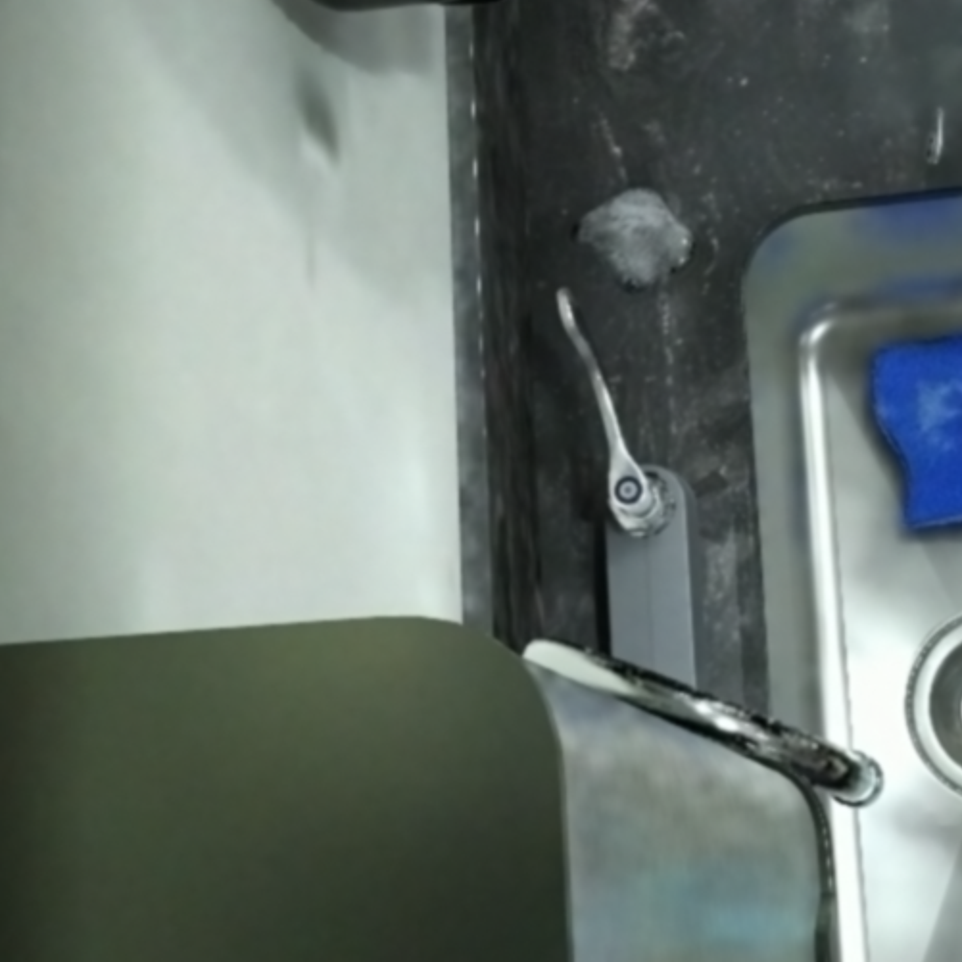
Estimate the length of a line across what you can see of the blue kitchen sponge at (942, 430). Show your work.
Actual span ≈ 11.1 cm
Endpoints: (927, 339), (959, 522)
Span in the image = √((959 − 927)² + (522 − 339)²) = 186 px
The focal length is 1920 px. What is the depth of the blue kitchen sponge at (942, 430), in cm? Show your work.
Depth = focal length × actual span / span in the image = 1920 × 11.1 / 186 = 114.6 cm
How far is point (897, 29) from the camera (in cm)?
106.6
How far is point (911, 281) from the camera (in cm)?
117.1
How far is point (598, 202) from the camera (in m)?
1.07
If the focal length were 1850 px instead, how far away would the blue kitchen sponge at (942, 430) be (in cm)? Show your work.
Depth = focal length × actual span / span in the image = 1850 × 11.1 / 186 = 110.4 cm
